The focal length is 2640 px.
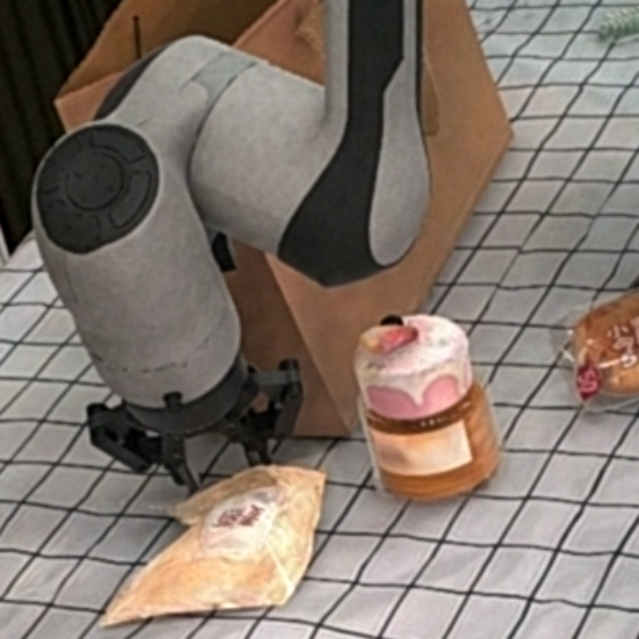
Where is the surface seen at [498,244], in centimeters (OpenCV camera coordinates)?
(12.8, -5.3, 188.6)

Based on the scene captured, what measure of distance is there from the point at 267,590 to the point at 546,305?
0.341 m

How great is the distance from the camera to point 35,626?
161.1 cm

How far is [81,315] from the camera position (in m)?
1.431

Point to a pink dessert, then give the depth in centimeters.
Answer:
(403,366), 157.4 centimeters

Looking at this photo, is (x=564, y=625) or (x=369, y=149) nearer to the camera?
(x=369, y=149)

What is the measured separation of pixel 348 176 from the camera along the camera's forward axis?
4.557 ft

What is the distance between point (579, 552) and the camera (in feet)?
5.086

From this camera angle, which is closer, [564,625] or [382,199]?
[382,199]

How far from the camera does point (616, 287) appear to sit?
179.9 centimetres

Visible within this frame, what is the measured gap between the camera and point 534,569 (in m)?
1.543

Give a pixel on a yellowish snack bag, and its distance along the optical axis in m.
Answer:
(259, 508), 1.609 m

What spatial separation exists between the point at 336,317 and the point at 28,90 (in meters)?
0.902

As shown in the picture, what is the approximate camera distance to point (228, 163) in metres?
1.421

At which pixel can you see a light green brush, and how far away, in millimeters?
[628,27], 2134 millimeters

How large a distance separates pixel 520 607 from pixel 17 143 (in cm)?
115.4

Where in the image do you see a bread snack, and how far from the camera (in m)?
[607, 358], 1.642 m

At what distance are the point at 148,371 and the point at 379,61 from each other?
0.229 m

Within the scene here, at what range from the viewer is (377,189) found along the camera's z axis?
55.08 inches

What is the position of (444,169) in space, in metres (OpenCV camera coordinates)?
(0.090, -0.107, 1.897)
